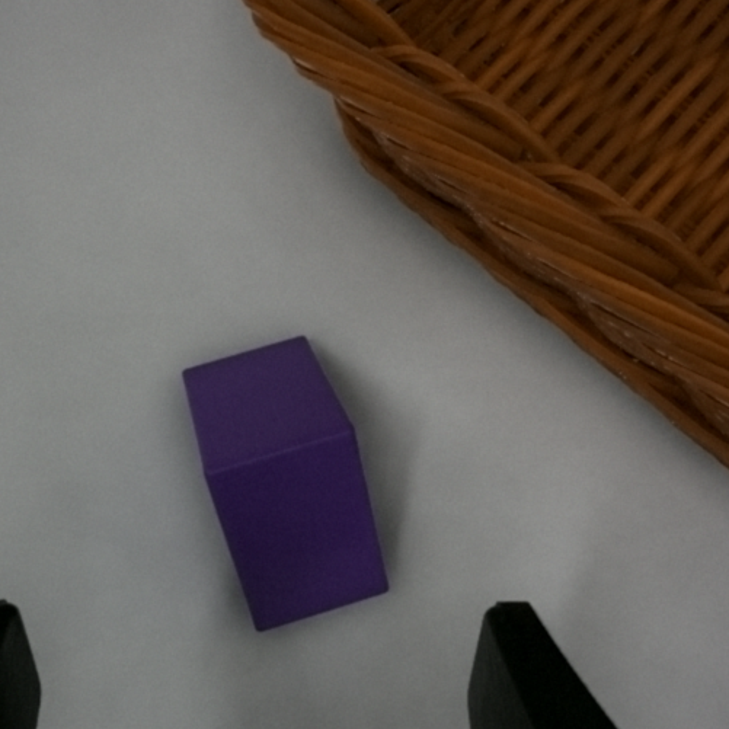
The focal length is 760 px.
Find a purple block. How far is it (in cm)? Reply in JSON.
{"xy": [310, 463], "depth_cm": 13.9}
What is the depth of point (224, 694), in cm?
15.2
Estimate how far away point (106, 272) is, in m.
0.173
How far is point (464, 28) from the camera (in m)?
0.181
